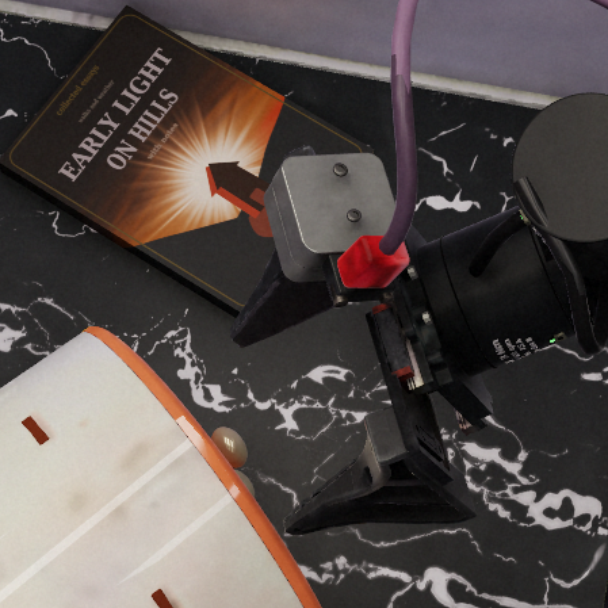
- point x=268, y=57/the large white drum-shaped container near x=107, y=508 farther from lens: Point x=268, y=57.
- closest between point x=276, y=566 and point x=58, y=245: Point x=276, y=566.
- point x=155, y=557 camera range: 99.3 cm.
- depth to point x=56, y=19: 141.5 cm.
